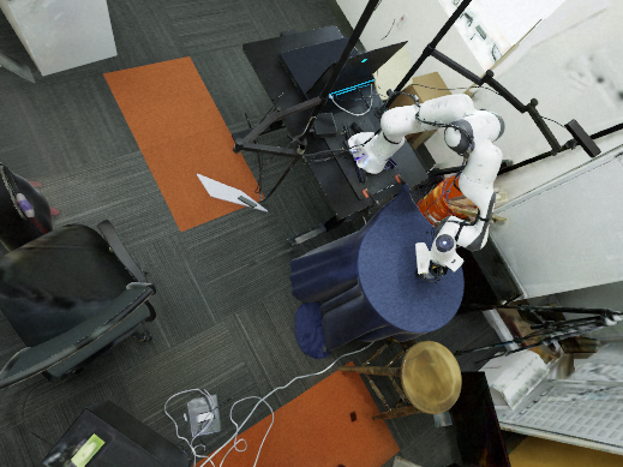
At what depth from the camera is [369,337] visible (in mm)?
1943

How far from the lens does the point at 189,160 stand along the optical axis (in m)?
2.472

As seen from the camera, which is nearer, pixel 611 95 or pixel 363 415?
pixel 611 95

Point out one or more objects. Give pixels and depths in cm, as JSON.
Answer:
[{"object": "office chair", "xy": [70, 276], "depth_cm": 157.5}, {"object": "black bag", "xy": [27, 203], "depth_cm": 159.1}, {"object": "stool", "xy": [423, 383], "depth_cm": 185.3}, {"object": "computer", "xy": [125, 454], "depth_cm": 142.5}]

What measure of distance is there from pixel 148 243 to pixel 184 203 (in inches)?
13.33

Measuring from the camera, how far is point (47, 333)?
148.6 centimetres

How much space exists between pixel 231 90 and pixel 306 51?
98.8cm

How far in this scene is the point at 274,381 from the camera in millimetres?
2188

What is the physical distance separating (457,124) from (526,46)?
1.367 meters

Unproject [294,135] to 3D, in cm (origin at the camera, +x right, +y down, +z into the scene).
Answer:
(-8.5, -47.3, 180.6)

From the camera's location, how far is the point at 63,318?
152.0 cm

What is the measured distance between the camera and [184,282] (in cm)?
220.5

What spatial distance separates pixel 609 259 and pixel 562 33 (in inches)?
47.44

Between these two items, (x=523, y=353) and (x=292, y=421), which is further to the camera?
(x=523, y=353)

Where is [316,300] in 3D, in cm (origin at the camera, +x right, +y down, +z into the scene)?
(2.6, 43.0, 236.4)

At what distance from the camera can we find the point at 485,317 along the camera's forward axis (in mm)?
2825

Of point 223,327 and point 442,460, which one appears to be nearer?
point 223,327

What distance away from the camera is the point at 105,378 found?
1.914 meters
